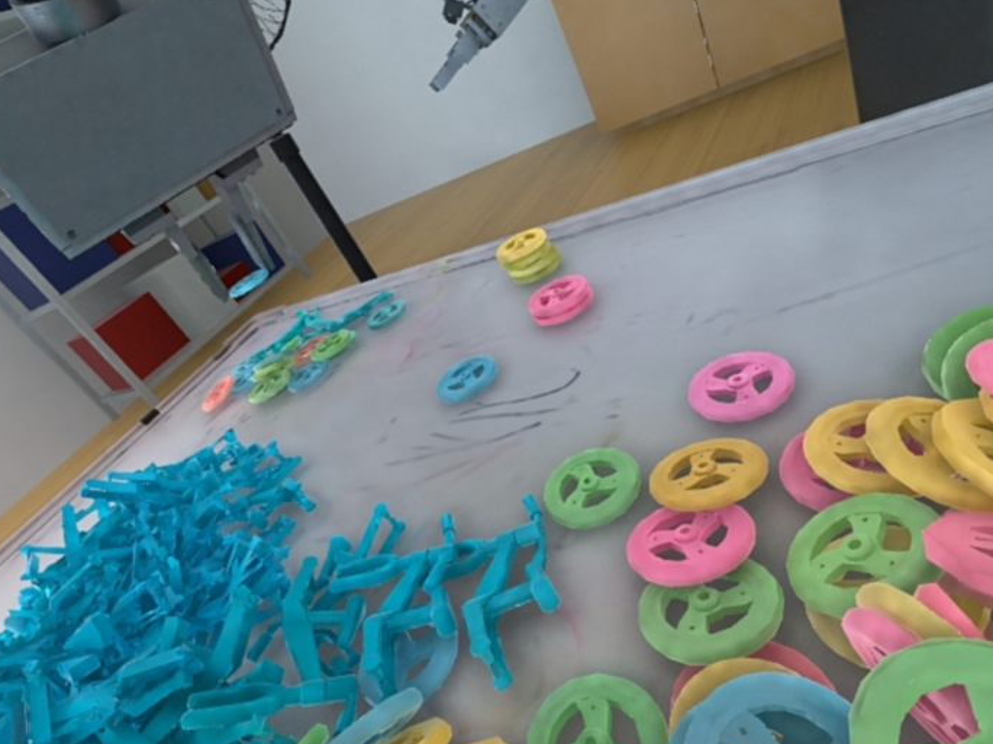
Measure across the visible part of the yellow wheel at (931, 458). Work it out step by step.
Real size ≈ 2.8 cm
Endpoints: (890, 399), (967, 511)
Size in pixels = √((967 - 890)² + (511 - 399)²) = 136 px
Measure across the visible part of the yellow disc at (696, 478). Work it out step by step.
Real size ≈ 3.0 cm
Endpoints: (649, 490), (768, 460)
Size in pixels = √((768 - 649)² + (490 - 460)²) = 123 px
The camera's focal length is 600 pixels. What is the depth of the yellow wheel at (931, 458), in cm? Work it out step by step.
Distance = focal length · real size / size in pixels = 600 · 2.8 / 136 = 12.4 cm
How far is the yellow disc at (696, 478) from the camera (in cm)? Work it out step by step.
Distance = focal length · real size / size in pixels = 600 · 3.0 / 123 = 14.6 cm
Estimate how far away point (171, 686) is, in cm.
15.8
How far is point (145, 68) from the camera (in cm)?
29.1
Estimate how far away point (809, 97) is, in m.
1.685
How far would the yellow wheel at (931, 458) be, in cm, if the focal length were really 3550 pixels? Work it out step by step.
Distance = focal length · real size / size in pixels = 3550 · 2.8 / 136 = 73.1 cm
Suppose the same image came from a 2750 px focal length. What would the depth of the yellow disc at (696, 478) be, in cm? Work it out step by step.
Distance = focal length · real size / size in pixels = 2750 · 3.0 / 123 = 67.1 cm
